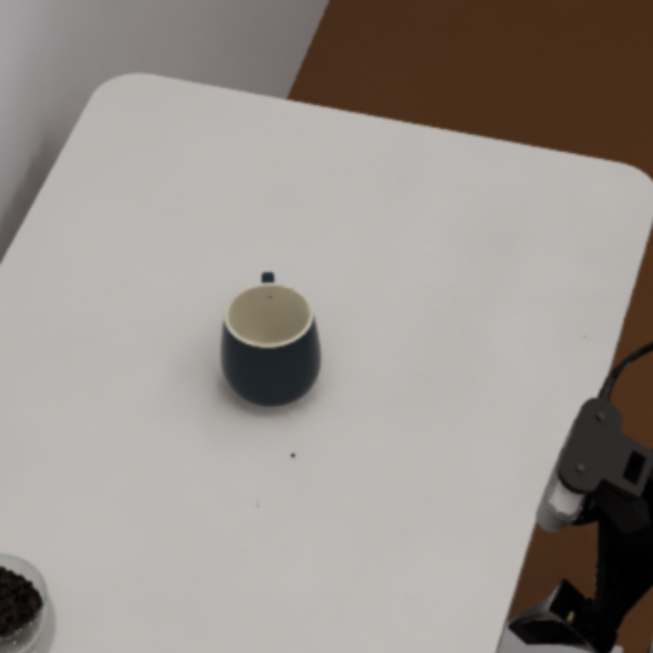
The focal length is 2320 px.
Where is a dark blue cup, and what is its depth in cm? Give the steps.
Position in the image: (269, 354)
Endpoints: (271, 272), (271, 406)
Apparent size = 406 − 272 = 134 px
Real size ≈ 12.8 cm
Depth = focal length × real size / apparent size = 2320 × 12.8 / 134 = 221.6 cm
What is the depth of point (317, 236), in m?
2.28
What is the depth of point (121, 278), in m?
2.24
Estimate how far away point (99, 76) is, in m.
2.63
